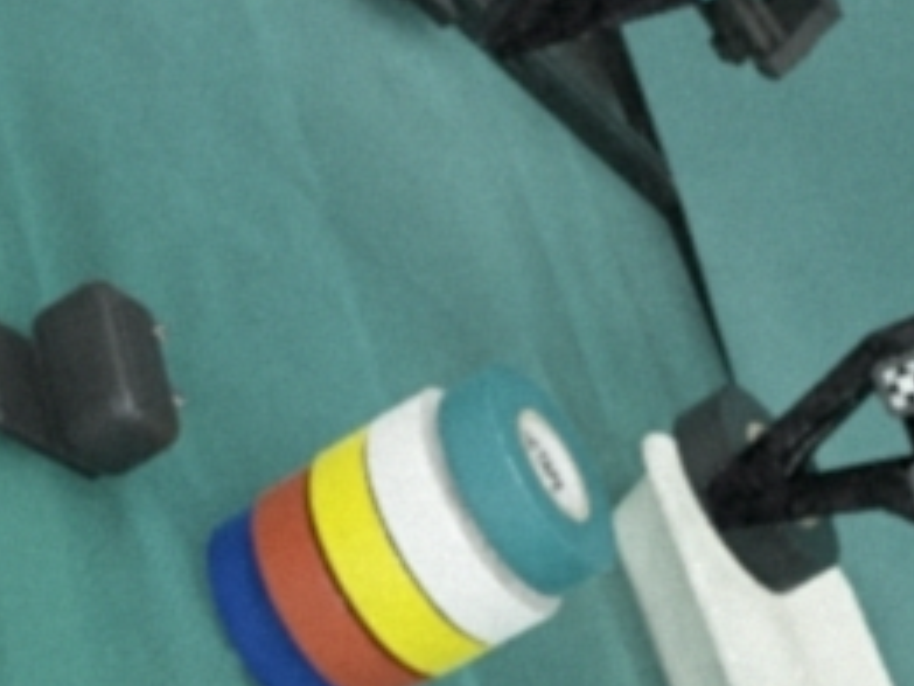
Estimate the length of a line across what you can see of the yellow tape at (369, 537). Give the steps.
Actual size ≈ 7.6 cm
Edge pixels: (325, 451), (449, 671)
Apparent size = √((449 − 325)² + (671 − 451)²) = 253 px
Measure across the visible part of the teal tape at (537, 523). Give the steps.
Actual size ≈ 6.9 cm
Edge pixels: (469, 378), (582, 584)
Apparent size = √((582 − 469)² + (584 − 378)²) = 235 px
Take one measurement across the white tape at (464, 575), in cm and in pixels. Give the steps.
Actual size ≈ 7.5 cm
Edge pixels: (388, 413), (513, 636)
Apparent size = √((513 − 388)² + (636 − 413)²) = 256 px
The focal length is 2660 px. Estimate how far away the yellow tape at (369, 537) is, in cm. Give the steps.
Distance = focal length × actual size ÷ apparent size = 2660 × 7.6 ÷ 253 = 79.9 cm
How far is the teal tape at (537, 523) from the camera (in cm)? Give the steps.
Distance = focal length × actual size ÷ apparent size = 2660 × 6.9 ÷ 235 = 78.1 cm
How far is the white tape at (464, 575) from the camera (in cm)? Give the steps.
Distance = focal length × actual size ÷ apparent size = 2660 × 7.5 ÷ 256 = 77.9 cm
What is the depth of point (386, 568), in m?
0.77
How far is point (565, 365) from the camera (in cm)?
123.7
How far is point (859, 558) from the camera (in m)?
1.42
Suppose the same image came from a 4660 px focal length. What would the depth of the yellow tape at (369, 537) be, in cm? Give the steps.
Distance = focal length × actual size ÷ apparent size = 4660 × 7.6 ÷ 253 = 140.0 cm
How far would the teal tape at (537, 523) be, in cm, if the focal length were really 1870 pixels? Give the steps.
Distance = focal length × actual size ÷ apparent size = 1870 × 6.9 ÷ 235 = 54.9 cm
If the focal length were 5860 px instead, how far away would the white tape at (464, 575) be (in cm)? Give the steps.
Distance = focal length × actual size ÷ apparent size = 5860 × 7.5 ÷ 256 = 171.7 cm
